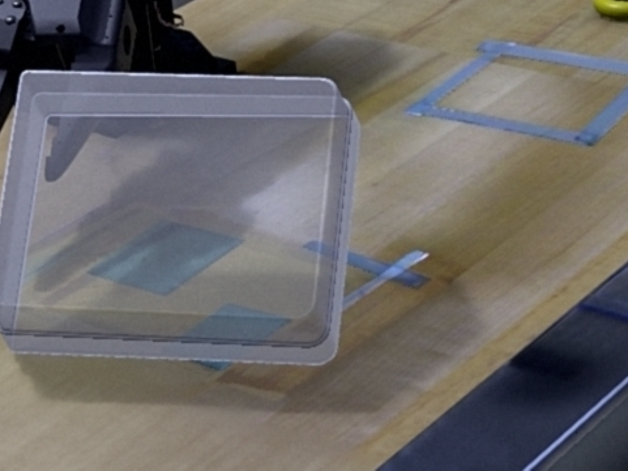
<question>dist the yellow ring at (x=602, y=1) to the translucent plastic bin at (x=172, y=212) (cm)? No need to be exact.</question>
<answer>42 cm</answer>
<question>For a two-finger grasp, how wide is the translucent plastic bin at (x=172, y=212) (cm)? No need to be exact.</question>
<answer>15 cm</answer>
